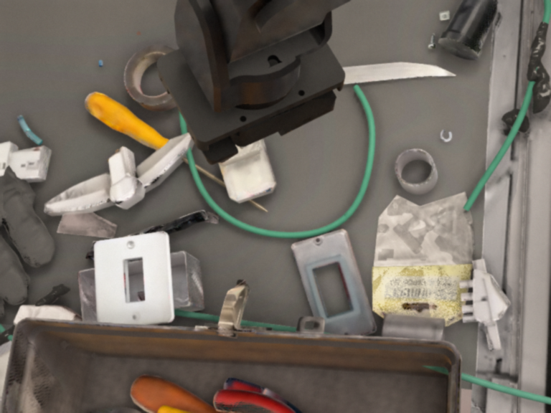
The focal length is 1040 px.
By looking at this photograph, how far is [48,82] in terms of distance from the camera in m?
0.962

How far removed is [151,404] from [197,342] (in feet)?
0.294

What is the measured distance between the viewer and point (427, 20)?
2.897ft

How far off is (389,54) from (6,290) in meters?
0.391

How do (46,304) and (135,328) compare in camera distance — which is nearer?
(135,328)

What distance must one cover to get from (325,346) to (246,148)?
0.200 metres

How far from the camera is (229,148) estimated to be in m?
0.649

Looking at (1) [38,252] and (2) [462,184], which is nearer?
(2) [462,184]

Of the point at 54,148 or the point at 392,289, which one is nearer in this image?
the point at 392,289

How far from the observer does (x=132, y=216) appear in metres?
0.912

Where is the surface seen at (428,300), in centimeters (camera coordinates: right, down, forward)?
(12.3, 7.5, 82.8)

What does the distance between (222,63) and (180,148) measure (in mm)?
340

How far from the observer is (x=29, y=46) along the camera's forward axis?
3.199 ft

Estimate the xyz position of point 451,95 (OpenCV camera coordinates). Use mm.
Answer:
(147, -93, 864)

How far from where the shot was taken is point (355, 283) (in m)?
0.841

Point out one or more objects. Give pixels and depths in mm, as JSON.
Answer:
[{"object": "white plastic fitting", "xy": [94, 196], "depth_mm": 905}, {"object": "gray tape roll", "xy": [159, 105], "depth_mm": 909}, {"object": "yellow handled screwdriver", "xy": [112, 111], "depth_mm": 912}, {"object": "white switch cover plate", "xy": [158, 245], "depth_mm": 848}]

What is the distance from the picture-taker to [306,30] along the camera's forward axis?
0.593m

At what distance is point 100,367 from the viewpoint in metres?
0.876
